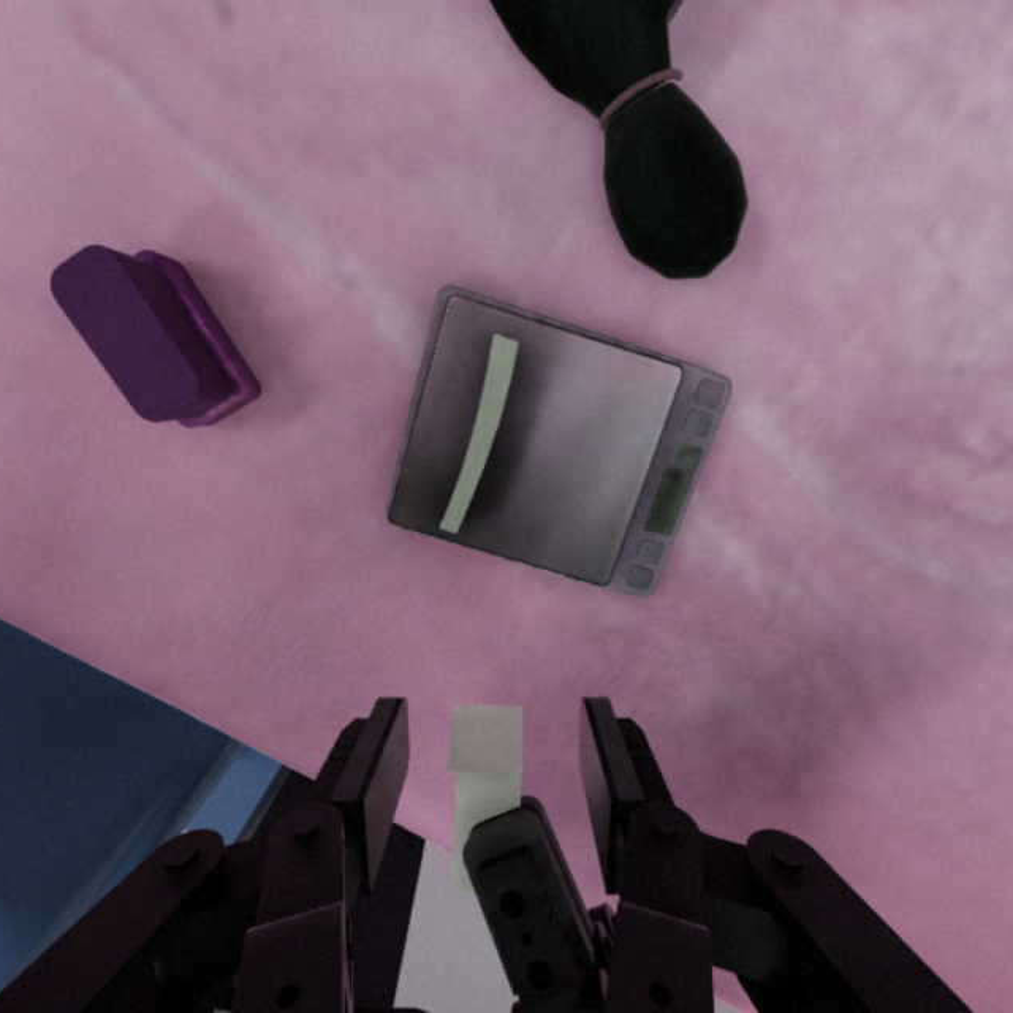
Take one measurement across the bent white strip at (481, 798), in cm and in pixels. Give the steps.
Real size ≈ 1.8 cm
Edges: (455, 798), (520, 798)
Size in the image = 520 - 455 = 65 px
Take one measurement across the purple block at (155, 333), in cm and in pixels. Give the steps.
Real size ≈ 4.8 cm
Edges: (104, 367), (205, 300)
Size in the image = √((205 - 104)² + (367 - 300)²) = 121 px
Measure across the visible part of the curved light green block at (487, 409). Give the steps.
Real size ≈ 7.6 cm
Edges: (453, 533), (507, 337)
Size in the image = √((507 - 453)² + (533 - 337)²) = 203 px
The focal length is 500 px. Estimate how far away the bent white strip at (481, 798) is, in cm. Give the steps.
Distance from the camera = focal length · real size / size in the image = 500 · 1.8 / 65 = 13.8 cm
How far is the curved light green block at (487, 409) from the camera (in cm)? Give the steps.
Distance from the camera = focal length · real size / size in the image = 500 · 7.6 / 203 = 18.7 cm
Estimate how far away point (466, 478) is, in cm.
19.2
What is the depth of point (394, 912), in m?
0.39
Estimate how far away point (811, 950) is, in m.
0.07
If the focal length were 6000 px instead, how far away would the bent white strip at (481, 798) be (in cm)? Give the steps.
Distance from the camera = focal length · real size / size in the image = 6000 · 1.8 / 65 = 166.2 cm
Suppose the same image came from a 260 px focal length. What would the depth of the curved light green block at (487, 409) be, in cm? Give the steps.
Distance from the camera = focal length · real size / size in the image = 260 · 7.6 / 203 = 9.7 cm
